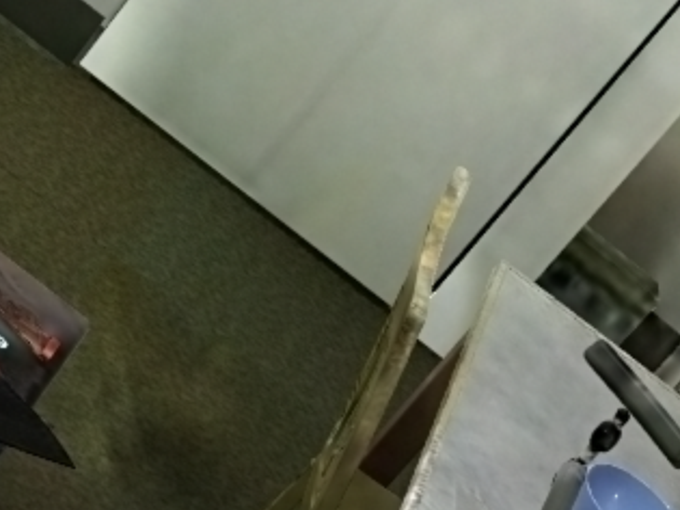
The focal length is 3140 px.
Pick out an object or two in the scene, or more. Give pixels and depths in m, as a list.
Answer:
- dark printed package [20,320]: 3.966 m

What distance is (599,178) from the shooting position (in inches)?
214.95

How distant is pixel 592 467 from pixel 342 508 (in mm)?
465

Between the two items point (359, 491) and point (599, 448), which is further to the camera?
point (359, 491)

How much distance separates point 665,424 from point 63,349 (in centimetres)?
96.2

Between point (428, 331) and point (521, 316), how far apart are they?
1.503 m

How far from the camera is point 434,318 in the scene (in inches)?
221.62

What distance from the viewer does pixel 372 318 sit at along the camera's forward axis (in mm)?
5614

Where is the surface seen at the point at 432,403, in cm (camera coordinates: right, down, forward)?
(12.6, 20.0, 425.6)

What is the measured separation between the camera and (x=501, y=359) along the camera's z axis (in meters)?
4.013

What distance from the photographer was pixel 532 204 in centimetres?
550.5

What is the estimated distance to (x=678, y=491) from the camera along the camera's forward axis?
4.047m

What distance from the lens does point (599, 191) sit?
546.9cm

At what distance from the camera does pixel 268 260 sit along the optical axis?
5525 mm

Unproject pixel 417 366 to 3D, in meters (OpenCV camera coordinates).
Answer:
(0.138, 0.197, 5.588)

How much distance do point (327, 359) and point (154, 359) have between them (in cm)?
44.7
